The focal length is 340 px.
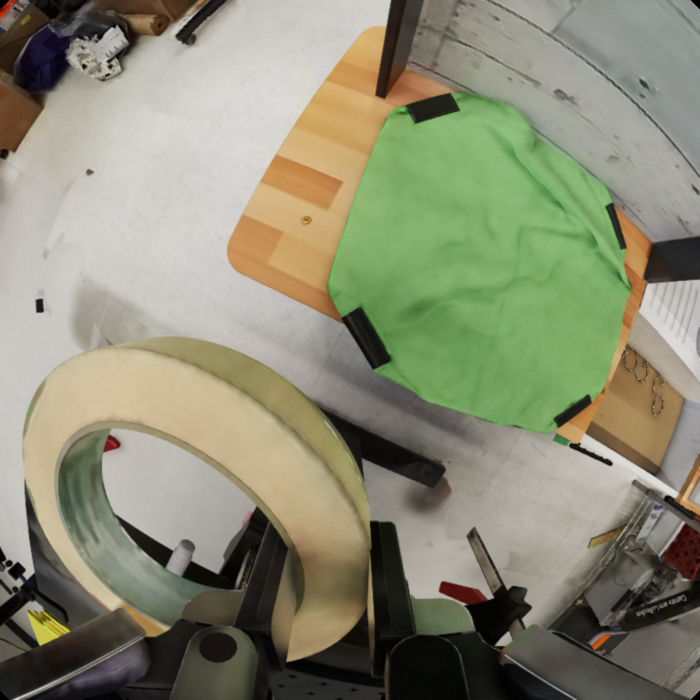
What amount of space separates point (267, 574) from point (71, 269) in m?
1.201

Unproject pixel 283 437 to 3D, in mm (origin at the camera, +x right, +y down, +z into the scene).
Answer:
(-13, 17, 63)

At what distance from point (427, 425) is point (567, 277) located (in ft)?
2.221

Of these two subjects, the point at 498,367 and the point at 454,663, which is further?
the point at 498,367

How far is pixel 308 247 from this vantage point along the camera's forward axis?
262mm

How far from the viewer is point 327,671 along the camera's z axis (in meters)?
0.169

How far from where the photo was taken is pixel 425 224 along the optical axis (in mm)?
257

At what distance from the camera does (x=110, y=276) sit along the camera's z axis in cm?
81.6

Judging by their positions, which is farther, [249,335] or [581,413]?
[249,335]

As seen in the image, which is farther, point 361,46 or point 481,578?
point 481,578

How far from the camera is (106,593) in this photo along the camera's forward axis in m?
0.073

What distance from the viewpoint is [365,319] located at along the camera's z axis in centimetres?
25.7

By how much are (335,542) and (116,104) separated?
53.55 inches

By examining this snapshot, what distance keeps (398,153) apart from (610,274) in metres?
0.241

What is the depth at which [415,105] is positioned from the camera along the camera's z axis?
23.7 centimetres

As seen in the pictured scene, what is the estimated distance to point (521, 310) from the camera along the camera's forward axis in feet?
0.884

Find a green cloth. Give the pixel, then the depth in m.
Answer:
(507, 307), 0.270 m

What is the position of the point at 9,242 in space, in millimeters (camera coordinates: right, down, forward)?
(-1330, -418, 781)
